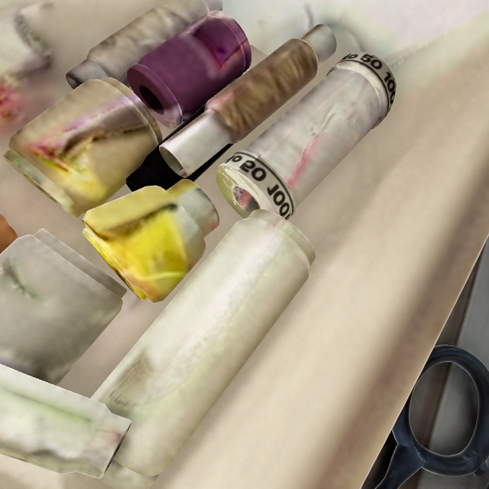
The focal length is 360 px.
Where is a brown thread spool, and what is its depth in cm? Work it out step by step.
Pixel: (251, 102)
Edge pixels: (235, 80), (267, 118)
Apparent span = √((267 - 235)² + (118 - 80)²) = 50 px
True span ≈ 1.1 cm
Depth = focal length × true span / apparent span = 360 × 1.1 / 50 = 7.9 cm
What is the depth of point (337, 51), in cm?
9.9
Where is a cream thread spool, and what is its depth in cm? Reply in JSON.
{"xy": [173, 363], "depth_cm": 6.1}
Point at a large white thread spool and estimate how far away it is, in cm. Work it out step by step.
Pixel: (364, 102)
Edge pixels: (234, 209), (391, 72)
Apparent span = √((391 - 234)² + (209 - 72)²) = 208 px
True span ≈ 5.2 cm
Depth = focal length × true span / apparent span = 360 × 5.2 / 208 = 9.0 cm
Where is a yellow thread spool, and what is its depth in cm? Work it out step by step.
Pixel: (148, 225)
Edge pixels: (111, 268), (201, 189)
Apparent span = √((201 - 111)² + (268 - 189)²) = 120 px
True span ≈ 2.4 cm
Depth = focal length × true span / apparent span = 360 × 2.4 / 120 = 7.2 cm
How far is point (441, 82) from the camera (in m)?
0.078
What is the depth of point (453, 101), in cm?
7.3
